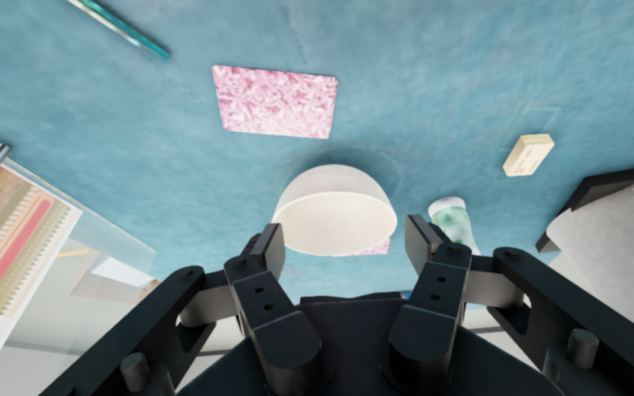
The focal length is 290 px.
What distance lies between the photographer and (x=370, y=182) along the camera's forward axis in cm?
24.3

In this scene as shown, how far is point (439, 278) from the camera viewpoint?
81 millimetres

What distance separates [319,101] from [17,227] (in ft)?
0.94

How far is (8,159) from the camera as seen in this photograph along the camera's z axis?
0.27m

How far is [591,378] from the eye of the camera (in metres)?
0.06

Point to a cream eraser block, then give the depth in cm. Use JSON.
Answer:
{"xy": [522, 160], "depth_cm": 25.4}

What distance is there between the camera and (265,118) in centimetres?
23.3

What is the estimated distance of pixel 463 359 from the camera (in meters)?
0.06

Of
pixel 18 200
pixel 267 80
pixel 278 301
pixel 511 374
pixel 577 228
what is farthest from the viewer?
pixel 577 228

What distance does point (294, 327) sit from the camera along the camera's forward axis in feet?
0.21

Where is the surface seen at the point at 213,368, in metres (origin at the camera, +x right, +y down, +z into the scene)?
(-0.024, 0.039, 0.067)

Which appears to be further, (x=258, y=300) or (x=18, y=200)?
(x=18, y=200)

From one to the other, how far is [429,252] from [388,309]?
0.147ft

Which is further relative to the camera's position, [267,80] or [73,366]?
[267,80]

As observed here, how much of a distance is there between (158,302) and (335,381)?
62 mm

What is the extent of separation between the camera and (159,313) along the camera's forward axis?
8.7cm

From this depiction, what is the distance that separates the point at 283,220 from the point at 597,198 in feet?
1.12

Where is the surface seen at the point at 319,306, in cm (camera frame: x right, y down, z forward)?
(0.1, 3.2, 8.4)

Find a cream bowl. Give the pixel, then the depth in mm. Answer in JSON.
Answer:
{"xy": [346, 225], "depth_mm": 321}

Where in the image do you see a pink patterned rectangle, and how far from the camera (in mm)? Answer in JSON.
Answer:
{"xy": [260, 109], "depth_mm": 226}
